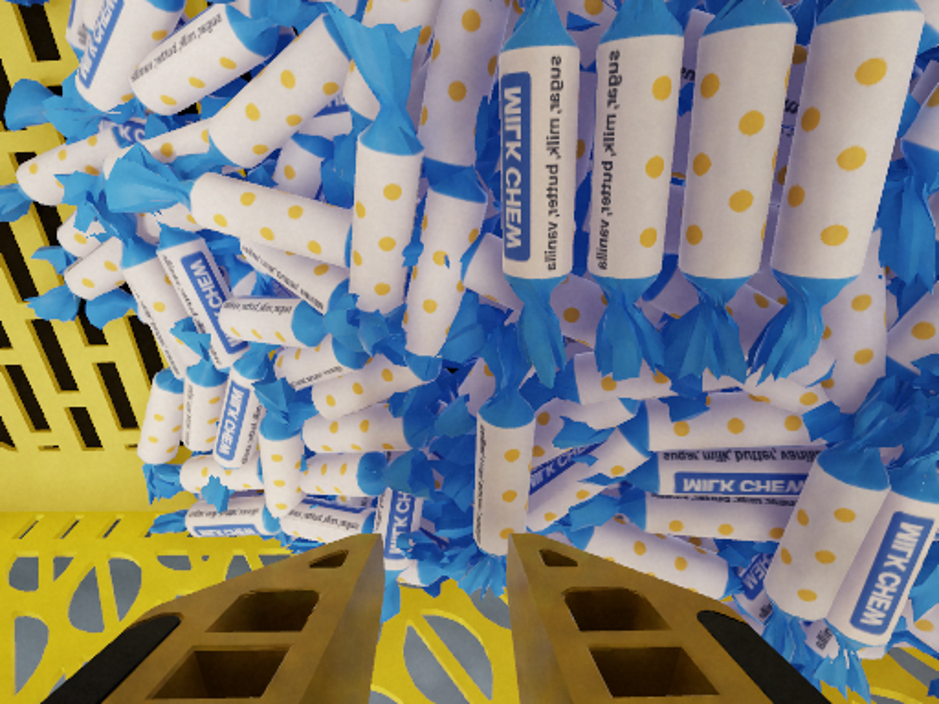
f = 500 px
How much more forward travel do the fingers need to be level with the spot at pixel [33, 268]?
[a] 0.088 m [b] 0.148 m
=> a
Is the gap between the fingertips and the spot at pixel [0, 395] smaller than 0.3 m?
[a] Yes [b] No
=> a
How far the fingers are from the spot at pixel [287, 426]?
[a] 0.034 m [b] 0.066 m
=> b
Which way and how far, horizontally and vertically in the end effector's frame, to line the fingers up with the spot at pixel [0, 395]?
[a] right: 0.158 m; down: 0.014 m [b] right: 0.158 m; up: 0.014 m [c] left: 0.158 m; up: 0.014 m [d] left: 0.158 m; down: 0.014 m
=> d
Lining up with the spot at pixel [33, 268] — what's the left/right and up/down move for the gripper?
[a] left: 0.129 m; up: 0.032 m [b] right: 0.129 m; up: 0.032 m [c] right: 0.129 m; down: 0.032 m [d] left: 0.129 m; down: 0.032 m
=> a
